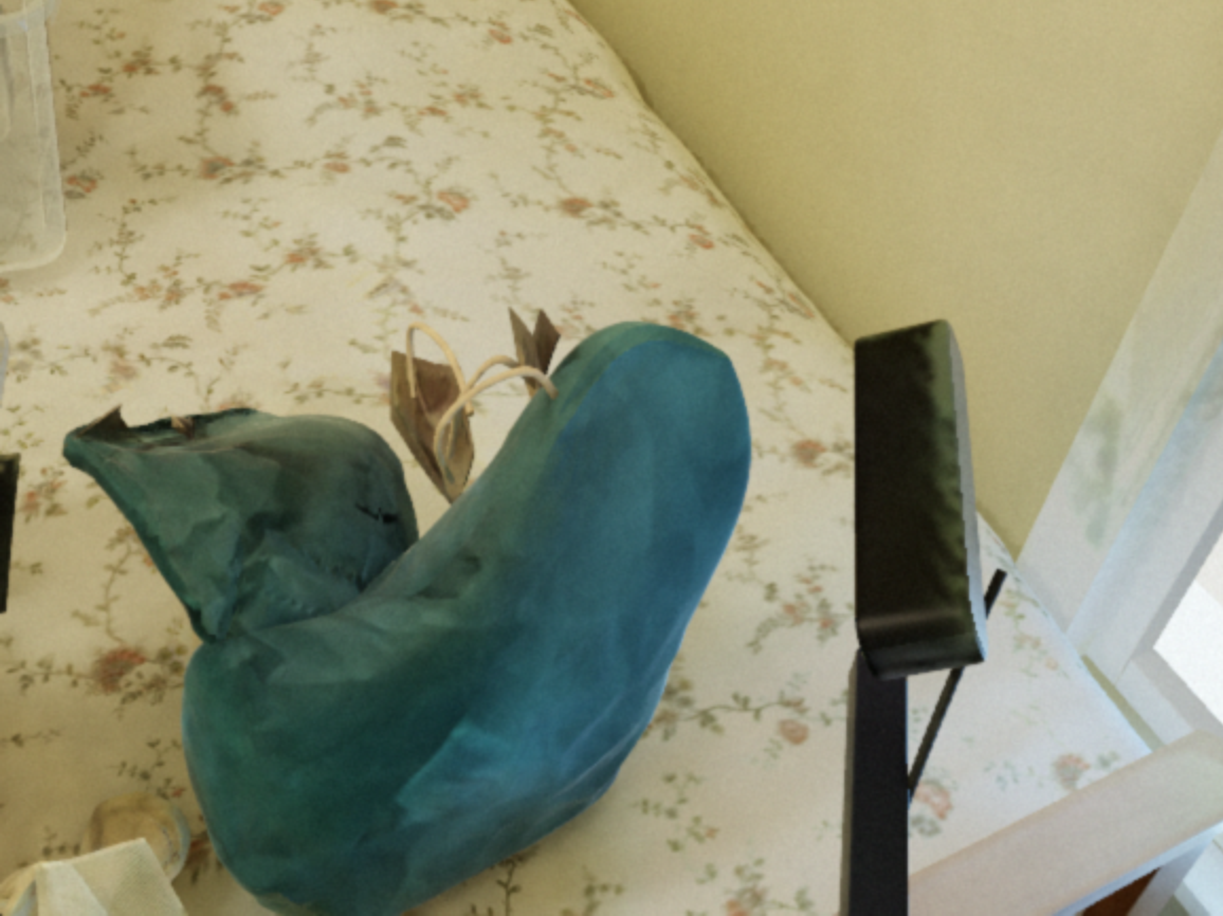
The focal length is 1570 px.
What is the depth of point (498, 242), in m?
1.519
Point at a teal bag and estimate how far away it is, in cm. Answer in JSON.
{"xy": [612, 502], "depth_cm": 89.1}
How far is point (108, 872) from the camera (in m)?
0.801
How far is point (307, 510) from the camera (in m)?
0.923
